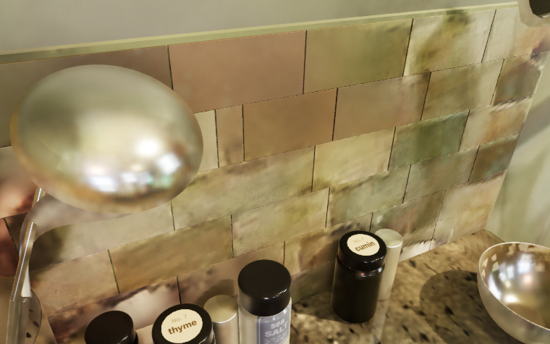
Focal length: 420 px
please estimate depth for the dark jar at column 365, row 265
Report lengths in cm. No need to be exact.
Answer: roughly 39 cm
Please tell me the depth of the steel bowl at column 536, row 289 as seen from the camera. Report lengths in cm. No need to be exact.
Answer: roughly 46 cm
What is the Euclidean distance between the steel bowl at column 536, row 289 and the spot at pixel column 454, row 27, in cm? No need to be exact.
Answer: roughly 30 cm
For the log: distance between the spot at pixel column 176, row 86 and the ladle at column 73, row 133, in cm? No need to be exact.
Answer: roughly 12 cm
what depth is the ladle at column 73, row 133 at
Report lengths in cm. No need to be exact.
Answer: roughly 17 cm
